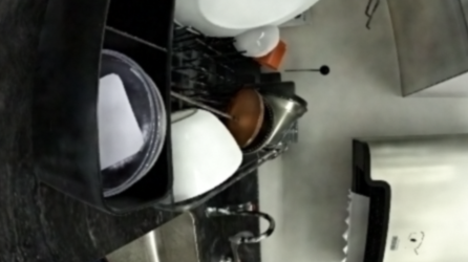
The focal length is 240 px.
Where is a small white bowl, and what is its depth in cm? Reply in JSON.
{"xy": [256, 45], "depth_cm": 33.4}
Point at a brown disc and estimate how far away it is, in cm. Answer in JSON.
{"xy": [238, 117], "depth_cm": 32.5}
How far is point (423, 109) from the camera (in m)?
0.461
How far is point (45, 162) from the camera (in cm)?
11.7
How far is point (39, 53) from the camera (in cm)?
12.6
